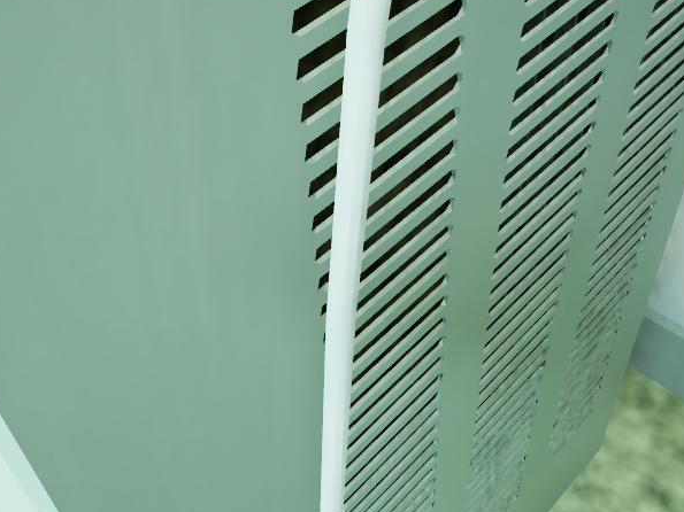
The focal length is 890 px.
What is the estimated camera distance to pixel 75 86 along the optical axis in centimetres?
17.7

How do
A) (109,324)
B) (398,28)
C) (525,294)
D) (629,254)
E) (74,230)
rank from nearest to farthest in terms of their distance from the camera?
(74,230) < (109,324) < (398,28) < (525,294) < (629,254)

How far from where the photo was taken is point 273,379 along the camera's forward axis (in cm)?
29.8

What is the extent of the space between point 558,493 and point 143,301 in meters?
0.635

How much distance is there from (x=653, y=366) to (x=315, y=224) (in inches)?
25.98

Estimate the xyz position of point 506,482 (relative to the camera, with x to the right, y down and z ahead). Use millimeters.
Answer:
(114, 157, 619)

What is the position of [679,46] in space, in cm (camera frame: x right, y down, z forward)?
(17.4, -10.8, 45.8)

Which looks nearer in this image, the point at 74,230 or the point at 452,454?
the point at 74,230

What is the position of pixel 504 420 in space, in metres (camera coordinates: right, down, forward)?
(0.097, 0.099, 0.537)

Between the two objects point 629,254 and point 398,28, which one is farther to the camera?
point 629,254

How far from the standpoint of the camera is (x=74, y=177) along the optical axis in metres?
0.189

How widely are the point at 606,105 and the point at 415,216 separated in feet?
0.454

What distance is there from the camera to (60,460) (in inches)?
9.22

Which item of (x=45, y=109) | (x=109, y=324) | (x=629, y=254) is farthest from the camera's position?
(x=629, y=254)

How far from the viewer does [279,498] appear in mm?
350

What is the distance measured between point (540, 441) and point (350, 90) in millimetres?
527

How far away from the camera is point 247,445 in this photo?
308 mm

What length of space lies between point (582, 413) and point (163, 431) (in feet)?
1.649

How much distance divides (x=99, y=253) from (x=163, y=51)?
0.050 meters

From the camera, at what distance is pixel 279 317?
0.282 m

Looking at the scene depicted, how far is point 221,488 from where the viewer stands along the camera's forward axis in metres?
0.309

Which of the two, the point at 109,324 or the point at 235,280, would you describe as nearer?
the point at 109,324

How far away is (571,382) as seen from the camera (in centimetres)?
61.9
